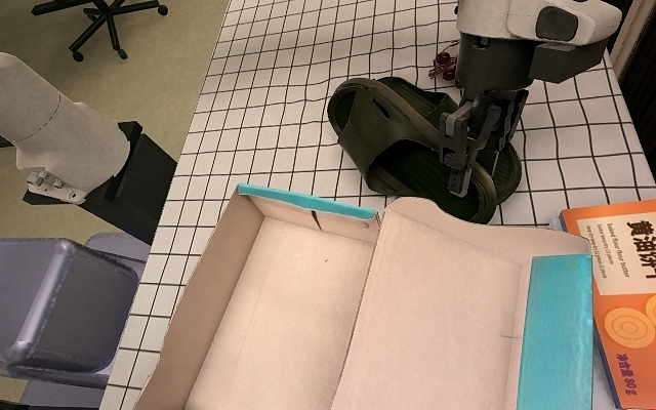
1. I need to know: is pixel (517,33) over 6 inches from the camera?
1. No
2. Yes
2
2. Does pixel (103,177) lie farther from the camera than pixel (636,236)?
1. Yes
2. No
1
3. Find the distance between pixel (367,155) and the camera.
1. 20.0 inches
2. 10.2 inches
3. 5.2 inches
1
